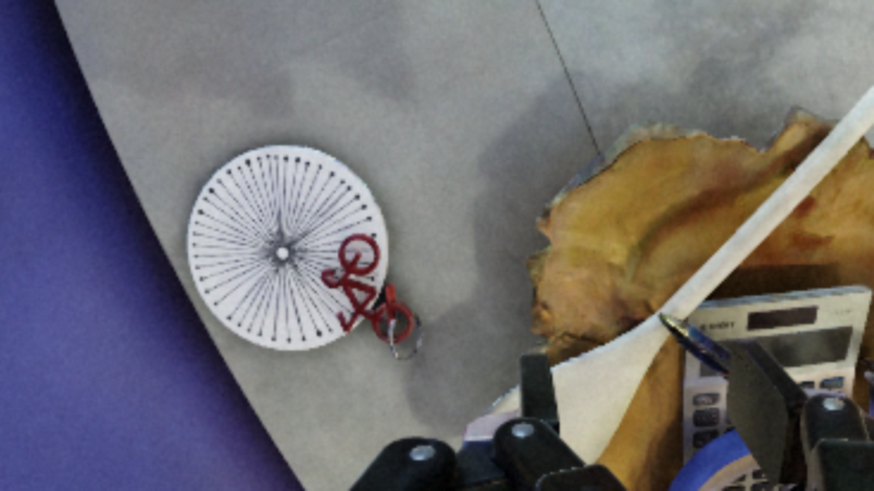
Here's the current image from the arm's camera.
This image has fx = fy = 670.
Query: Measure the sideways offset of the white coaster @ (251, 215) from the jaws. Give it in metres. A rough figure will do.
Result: Left by 0.16 metres.
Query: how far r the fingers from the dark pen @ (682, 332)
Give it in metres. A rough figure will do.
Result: 0.11 metres.
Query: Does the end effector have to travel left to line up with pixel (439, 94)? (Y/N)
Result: Y.
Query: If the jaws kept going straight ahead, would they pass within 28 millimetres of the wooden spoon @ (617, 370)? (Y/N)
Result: N.
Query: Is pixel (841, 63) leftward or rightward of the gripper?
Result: Right.
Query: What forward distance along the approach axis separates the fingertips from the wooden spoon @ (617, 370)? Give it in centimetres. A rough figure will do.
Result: 11 centimetres.
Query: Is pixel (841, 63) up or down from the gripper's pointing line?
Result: Up.
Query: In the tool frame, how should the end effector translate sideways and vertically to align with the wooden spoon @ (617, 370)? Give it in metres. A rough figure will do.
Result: Right by 0.01 metres, down by 0.05 metres.
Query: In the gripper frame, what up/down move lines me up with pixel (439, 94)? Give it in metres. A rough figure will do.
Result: Up by 0.07 metres.
